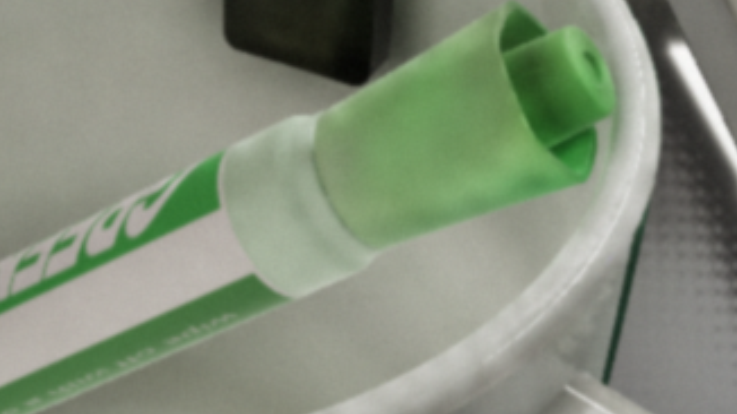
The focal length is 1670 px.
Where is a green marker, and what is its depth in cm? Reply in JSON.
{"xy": [206, 283], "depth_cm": 17.5}
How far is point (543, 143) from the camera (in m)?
0.162
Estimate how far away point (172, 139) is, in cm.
24.4
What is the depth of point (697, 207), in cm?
35.3
